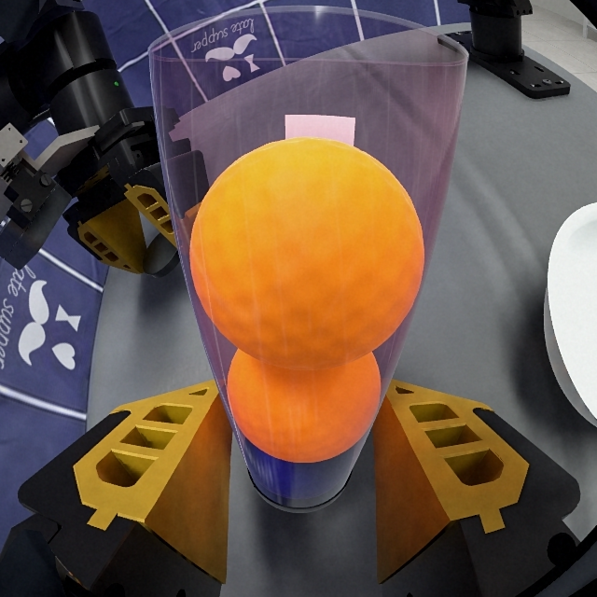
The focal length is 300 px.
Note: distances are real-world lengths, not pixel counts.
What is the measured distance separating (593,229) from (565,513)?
144mm

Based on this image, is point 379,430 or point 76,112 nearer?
point 379,430

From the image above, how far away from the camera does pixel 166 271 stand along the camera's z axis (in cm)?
19.7

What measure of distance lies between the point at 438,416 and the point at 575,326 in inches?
4.63

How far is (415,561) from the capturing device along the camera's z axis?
0.135 ft

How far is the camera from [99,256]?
19.4 centimetres

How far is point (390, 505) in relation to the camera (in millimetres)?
61

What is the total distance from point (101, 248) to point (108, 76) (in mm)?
124

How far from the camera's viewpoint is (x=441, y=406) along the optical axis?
6.9 centimetres

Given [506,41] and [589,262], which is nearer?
[589,262]

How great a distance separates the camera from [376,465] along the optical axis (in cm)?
8.1

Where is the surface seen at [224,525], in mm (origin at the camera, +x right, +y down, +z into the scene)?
(-21, 65, 68)

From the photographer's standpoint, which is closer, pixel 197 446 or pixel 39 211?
pixel 197 446

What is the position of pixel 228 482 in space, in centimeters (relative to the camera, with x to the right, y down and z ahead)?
(-2.1, 5.6, 8.0)

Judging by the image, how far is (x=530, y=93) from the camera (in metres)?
0.190

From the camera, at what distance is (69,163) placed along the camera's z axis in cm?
14.4

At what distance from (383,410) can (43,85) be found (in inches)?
10.05
